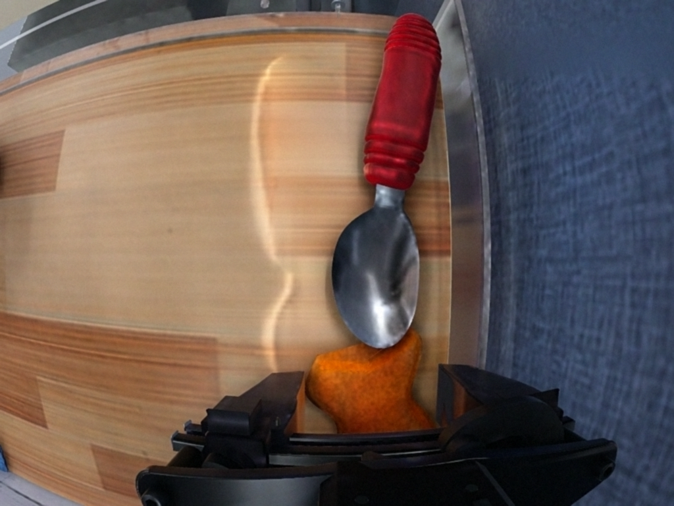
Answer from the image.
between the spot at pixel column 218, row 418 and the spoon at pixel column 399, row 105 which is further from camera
The spoon at pixel column 399, row 105.
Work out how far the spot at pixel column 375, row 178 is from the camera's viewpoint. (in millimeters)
114 mm.
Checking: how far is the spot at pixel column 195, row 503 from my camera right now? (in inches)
1.8 in.
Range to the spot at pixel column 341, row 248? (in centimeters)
11.6 cm.
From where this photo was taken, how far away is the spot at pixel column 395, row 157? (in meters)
0.110 m.
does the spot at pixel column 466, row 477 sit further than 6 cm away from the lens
No.
